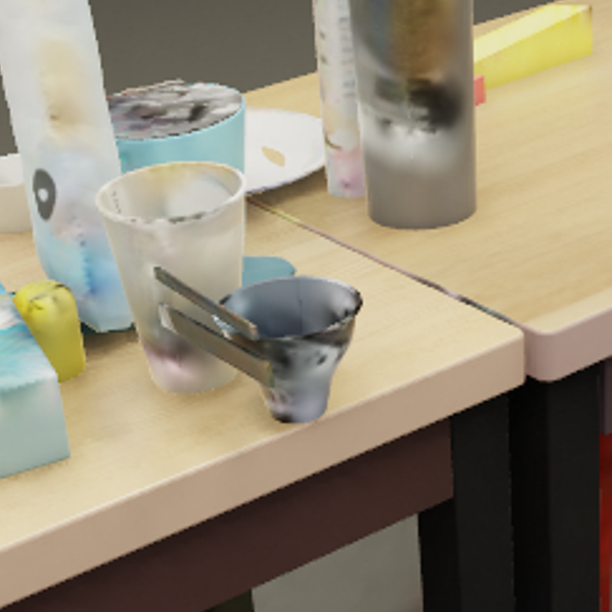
Input: Which of the spot at (522, 154) and the spot at (170, 210) is at the front, depth-wise?
Options: the spot at (170, 210) | the spot at (522, 154)
Output: the spot at (170, 210)
Input: Straight-line distance, the dark flask at (406, 91) to the spot at (522, 154)?
Options: 13.1 cm | 5.1 cm | 8.2 cm | 20.8 cm
Output: 20.8 cm
Input: Is the spot at (343, 386) less than 80 cm out from the lens?
Options: No | Yes
Output: No
